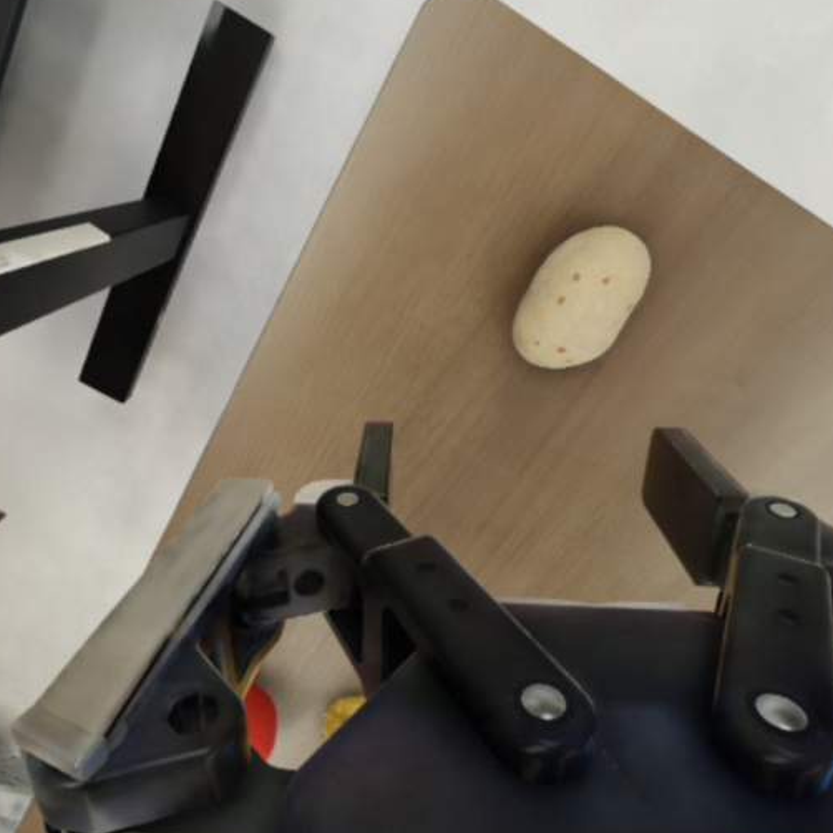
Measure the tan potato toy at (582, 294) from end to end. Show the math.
Actual span: about 6.0 cm
Edges: (539, 365), (623, 229)
Span in the image = sqrt((623 - 539)^2 + (365 - 229)^2) = 160 px
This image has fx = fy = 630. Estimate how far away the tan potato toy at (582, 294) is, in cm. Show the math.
Depth = focal length * actual span / span in the image = 630 * 6.0 / 160 = 23.6 cm
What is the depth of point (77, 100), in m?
0.912
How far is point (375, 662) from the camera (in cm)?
10.2
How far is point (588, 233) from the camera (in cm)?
24.4
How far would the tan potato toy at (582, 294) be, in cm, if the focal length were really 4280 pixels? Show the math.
Depth = focal length * actual span / span in the image = 4280 * 6.0 / 160 = 160.5 cm
